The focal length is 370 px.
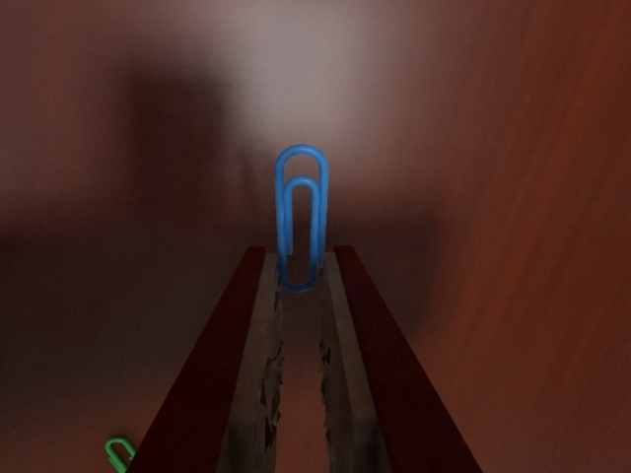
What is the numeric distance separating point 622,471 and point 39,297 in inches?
9.42

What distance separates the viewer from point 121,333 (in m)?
0.102

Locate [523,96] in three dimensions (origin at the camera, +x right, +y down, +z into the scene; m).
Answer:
(0.055, -0.037, 0.099)

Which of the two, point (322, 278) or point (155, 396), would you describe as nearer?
point (322, 278)

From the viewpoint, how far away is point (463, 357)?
127mm

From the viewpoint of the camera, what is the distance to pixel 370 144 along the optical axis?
96mm

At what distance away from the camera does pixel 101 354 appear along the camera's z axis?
10.3 cm

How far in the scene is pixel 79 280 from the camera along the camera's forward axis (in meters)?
0.094

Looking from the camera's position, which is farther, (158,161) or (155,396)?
(155,396)

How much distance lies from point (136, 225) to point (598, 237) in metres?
0.139

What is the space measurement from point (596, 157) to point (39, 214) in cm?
15.1

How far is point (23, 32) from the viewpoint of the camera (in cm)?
7.5

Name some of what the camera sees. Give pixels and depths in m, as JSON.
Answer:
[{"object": "blue paper clip", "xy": [318, 232], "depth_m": 0.059}, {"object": "green paper clip", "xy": [111, 456], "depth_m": 0.112}]

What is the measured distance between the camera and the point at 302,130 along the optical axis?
9.2 centimetres

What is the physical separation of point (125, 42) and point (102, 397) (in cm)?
9.5

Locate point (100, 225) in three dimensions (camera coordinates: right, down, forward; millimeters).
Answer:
(-53, -3, 91)

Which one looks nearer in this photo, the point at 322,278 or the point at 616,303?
the point at 322,278

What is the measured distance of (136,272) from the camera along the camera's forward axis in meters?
0.096
